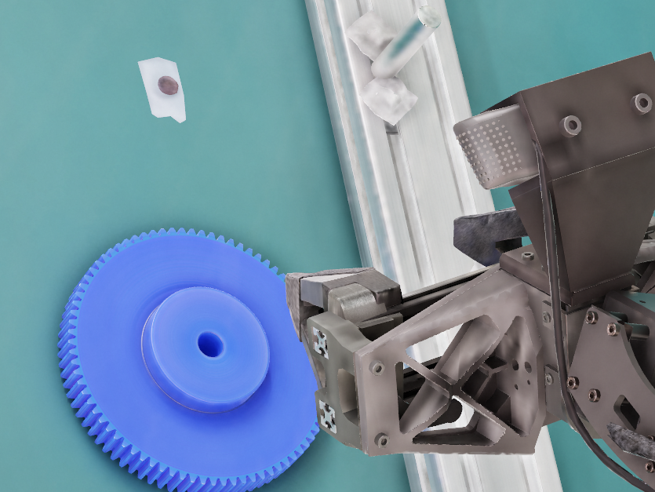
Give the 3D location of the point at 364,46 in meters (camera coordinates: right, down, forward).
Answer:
(0.017, -0.094, 1.264)

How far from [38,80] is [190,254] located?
10.9 centimetres

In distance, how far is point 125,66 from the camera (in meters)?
1.24

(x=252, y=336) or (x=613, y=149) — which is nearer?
(x=613, y=149)

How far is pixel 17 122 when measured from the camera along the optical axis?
1.21m

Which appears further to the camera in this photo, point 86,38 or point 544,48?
point 544,48

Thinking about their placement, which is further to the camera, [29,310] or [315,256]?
[315,256]

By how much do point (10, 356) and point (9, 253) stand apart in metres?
0.05

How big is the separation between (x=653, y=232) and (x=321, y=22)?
1.030 feet

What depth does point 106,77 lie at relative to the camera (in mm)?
1237

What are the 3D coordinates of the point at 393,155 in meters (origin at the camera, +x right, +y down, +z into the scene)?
(0.031, -0.042, 1.259)

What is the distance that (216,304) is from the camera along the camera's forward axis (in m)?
1.18

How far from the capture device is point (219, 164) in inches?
48.85

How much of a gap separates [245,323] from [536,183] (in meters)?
0.30

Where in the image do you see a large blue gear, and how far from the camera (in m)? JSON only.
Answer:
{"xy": [183, 408], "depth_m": 1.156}

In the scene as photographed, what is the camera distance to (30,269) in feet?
3.85

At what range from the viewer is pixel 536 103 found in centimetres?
89.8

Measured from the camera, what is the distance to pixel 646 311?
919mm
